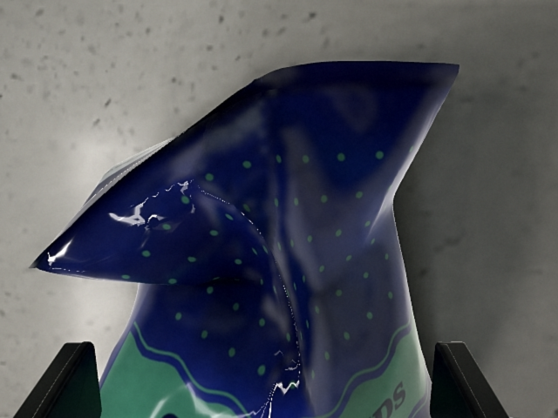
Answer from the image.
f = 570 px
Question: Say the depth of the spot at (x=42, y=52). Use millimetres.
Answer: 211

Question: Compute the depth of the spot at (x=293, y=29) in camera coordinates. Use millimetres.
Answer: 210

Question: State how much farther from the camera the spot at (x=114, y=318) is than the spot at (x=139, y=326). Use millimetres.
Answer: 36

Question: What's the camera depth reading for the spot at (x=168, y=406) (millimetres)?
Answer: 166

Question: Please report the distance between the lens and the spot at (x=401, y=225). Use millimetres.
Answer: 213

Question: distance the spot at (x=454, y=224) and the spot at (x=168, y=406)
Use millimetres.
Answer: 120

Question: Report the point-to-point distance between the spot at (x=42, y=52) and the spot at (x=401, y=225). Use millimetres.
Answer: 147

Question: Give an estimate of the distance between the spot at (x=293, y=29) and the spot at (x=139, y=326). Use millimetres.
Answer: 118

